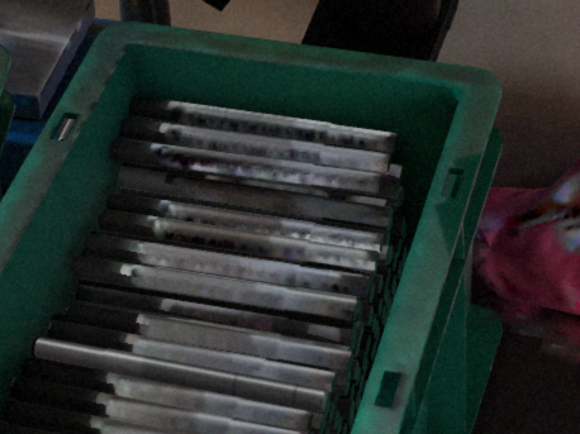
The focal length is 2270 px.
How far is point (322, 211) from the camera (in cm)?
109.7
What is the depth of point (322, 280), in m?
1.05
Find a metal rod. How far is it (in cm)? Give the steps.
Position in the image: (262, 391)
Edges: (34, 346), (326, 401)
Span in the image = √((326 - 34)² + (401 - 346)²) = 297 px
True span ≈ 13.9 cm
Distance = focal length × true span / span in the image = 2270 × 13.9 / 297 = 106.2 cm
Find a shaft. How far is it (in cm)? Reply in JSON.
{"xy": [169, 416], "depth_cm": 101.2}
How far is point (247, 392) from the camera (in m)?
1.01
